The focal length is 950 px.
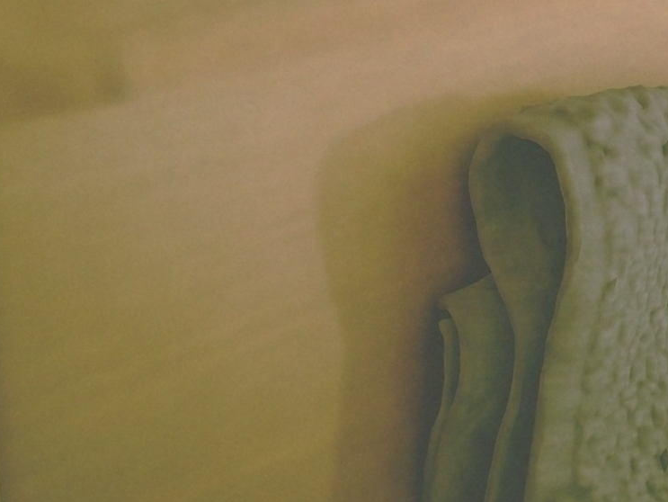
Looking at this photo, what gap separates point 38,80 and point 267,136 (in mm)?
33

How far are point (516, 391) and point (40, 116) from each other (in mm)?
75

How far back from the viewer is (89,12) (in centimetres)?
12.0

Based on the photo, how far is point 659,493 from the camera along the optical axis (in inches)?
5.52

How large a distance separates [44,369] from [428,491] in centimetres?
6.3

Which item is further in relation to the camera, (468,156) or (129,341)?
(468,156)

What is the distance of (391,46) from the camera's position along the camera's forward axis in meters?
0.148

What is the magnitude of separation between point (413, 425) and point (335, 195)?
0.125 feet

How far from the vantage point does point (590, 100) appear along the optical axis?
0.460 feet

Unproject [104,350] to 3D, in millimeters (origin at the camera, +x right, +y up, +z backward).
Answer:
(-29, -12, -120)

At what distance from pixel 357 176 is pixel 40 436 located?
58 mm

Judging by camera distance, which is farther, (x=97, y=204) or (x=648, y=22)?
(x=648, y=22)

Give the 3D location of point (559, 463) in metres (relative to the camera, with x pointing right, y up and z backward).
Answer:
(0.032, -0.030, -0.132)

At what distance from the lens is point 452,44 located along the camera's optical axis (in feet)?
0.510

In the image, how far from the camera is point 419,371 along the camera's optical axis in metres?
0.149

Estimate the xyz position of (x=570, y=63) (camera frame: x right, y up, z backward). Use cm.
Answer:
(4.3, 3.4, -17.2)

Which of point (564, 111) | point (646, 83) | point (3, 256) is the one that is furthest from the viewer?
point (646, 83)

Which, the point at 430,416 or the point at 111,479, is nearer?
the point at 111,479

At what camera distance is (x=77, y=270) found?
11.9cm

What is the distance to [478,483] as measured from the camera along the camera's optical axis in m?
0.145

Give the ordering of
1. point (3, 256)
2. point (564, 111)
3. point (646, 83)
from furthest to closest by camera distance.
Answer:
1. point (646, 83)
2. point (564, 111)
3. point (3, 256)

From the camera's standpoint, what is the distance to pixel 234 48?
132 millimetres

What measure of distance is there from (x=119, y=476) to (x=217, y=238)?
0.033 m
